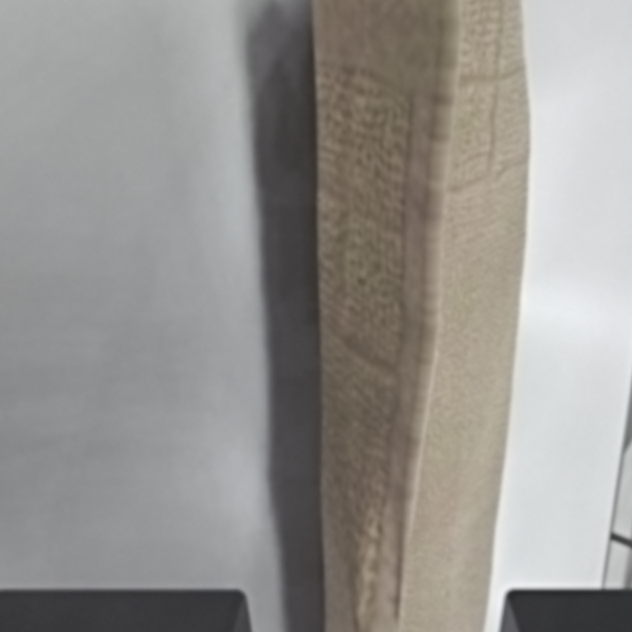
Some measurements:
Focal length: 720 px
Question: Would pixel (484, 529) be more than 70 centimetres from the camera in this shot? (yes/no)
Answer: no

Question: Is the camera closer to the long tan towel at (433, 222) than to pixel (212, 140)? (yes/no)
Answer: yes

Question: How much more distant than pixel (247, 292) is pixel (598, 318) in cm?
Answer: 24.2

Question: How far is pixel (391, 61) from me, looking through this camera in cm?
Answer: 11.0

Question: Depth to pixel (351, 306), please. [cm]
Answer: 14.0

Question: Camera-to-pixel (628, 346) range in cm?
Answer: 49.5

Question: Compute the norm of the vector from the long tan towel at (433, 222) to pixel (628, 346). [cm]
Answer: 43.5

